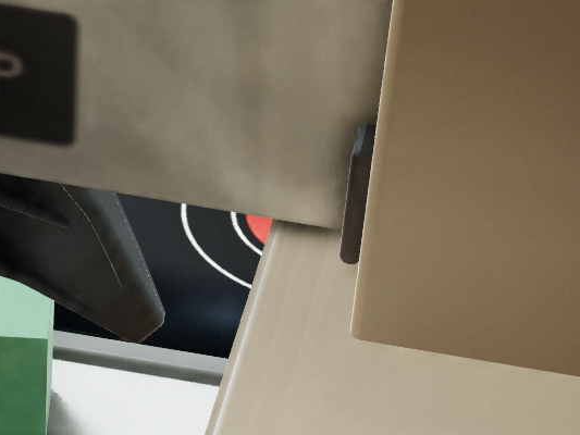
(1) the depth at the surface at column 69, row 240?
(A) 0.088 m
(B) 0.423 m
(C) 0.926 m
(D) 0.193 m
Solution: B
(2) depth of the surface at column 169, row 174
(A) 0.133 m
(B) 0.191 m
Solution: B
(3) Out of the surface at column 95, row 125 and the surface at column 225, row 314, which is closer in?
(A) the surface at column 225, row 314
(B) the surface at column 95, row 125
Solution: B
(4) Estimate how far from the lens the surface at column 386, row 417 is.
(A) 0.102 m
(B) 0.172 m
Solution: B
